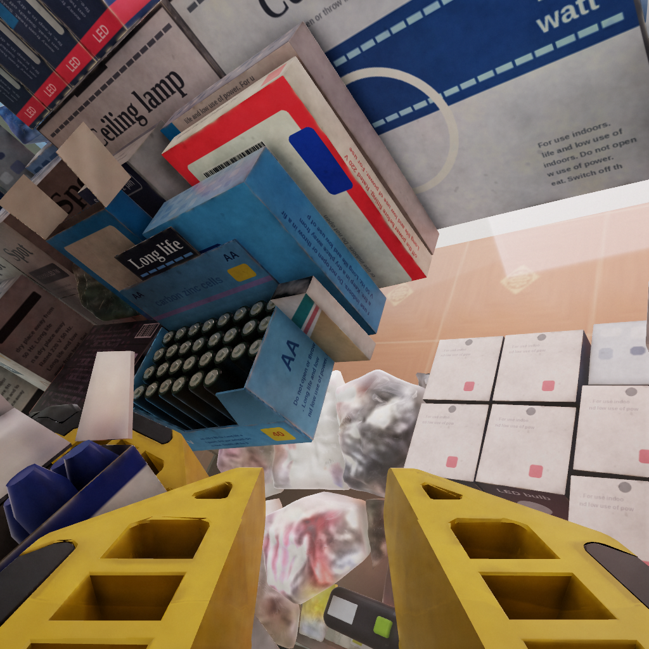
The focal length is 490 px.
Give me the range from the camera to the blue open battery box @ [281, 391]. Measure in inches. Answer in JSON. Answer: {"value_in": 9.9}
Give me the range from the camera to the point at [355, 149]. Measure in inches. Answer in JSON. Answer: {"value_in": 9.8}
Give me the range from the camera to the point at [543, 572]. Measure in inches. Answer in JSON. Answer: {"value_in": 2.3}
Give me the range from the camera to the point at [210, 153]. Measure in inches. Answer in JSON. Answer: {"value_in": 10.3}
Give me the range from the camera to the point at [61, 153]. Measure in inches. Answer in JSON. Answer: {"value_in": 9.9}
